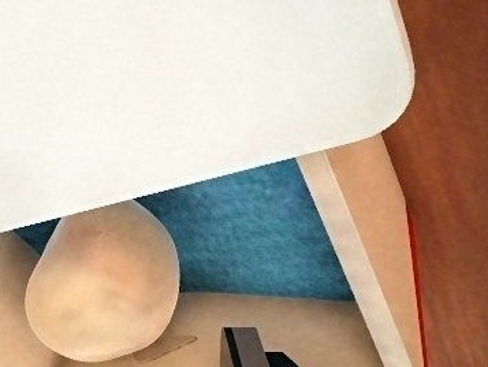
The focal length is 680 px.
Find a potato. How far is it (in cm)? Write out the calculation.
Location: (85, 299)
Opposite edges: (24, 303), (178, 264)
Apparent size = √((178 - 24)² + (303 - 264)²) = 159 px
Real size ≈ 4.2 cm
Distance = focal length · real size / apparent size = 680 · 4.2 / 159 = 18.0 cm
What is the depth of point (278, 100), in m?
0.105
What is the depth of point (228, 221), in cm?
18.4
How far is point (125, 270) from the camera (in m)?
0.167
